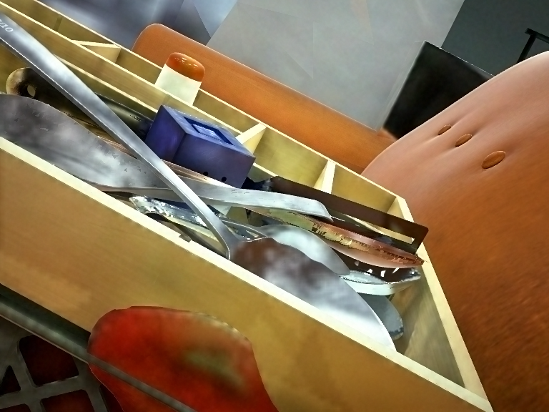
Question: Depth of the spot at pixel x=381, y=207 from the viewer?
[a] 24.2cm
[b] 45.9cm
Answer: [b] 45.9cm

Question: Distance of the spot at pixel x=532, y=229 from the lens?
[a] 35.3cm
[b] 20.2cm
[c] 61.6cm
[d] 107.4cm
Answer: [a] 35.3cm

Question: Roughly how far is the spot at pixel x=116, y=274 from the spot at pixel x=532, y=229 in the actual scene?
[a] 13.1cm
[b] 27.3cm
Answer: [b] 27.3cm

Question: The spot at pixel x=164, y=69 and the spot at pixel x=116, y=274: which is further from the camera?
[a] the spot at pixel x=116, y=274
[b] the spot at pixel x=164, y=69
Answer: [b] the spot at pixel x=164, y=69

Question: Find which of the spot at pixel x=355, y=206 and the spot at pixel x=491, y=106 lies farther from the camera.
[a] the spot at pixel x=355, y=206
[b] the spot at pixel x=491, y=106
Answer: [b] the spot at pixel x=491, y=106

Question: What depth would a depth sensor at the camera report for the spot at pixel x=349, y=146?
[a] 114.1cm
[b] 216.6cm
[c] 60.1cm
Answer: [a] 114.1cm

